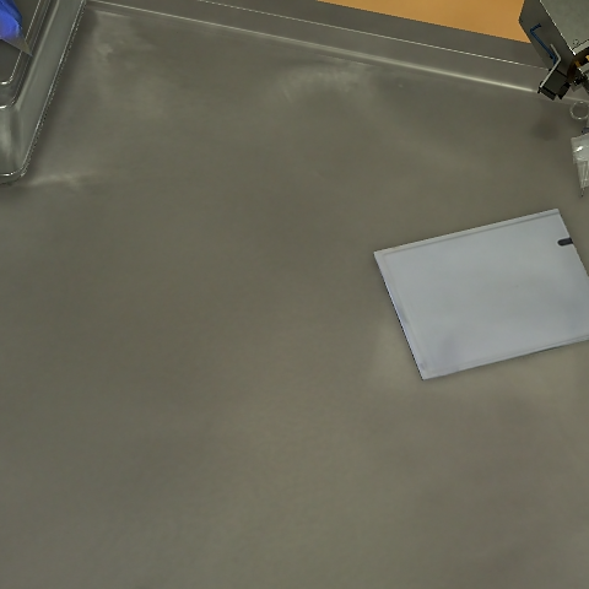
Query: What's the actual width of the flat rectangular panel at <540, 293> in meters?
Result: 0.20 meters
Query: Compute the depth of the flat rectangular panel at <540, 293> in camera coordinates. In meters, please.
Result: 2.96 meters
